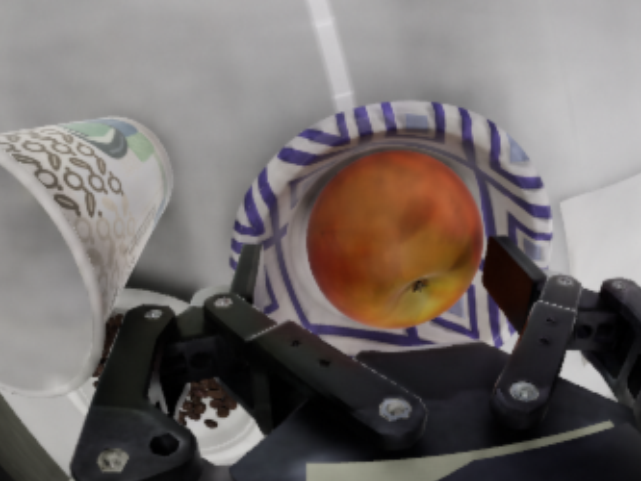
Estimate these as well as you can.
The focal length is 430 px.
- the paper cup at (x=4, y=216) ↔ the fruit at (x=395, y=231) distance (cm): 16.3
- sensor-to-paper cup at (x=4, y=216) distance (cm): 15.0
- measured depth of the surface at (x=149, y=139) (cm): 18.1
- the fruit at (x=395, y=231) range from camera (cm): 14.6
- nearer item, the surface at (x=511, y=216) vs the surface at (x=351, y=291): surface at (x=351, y=291)
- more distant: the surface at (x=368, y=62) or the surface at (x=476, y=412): surface at (x=368, y=62)
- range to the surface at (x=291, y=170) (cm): 16.4
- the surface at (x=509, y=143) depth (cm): 16.2
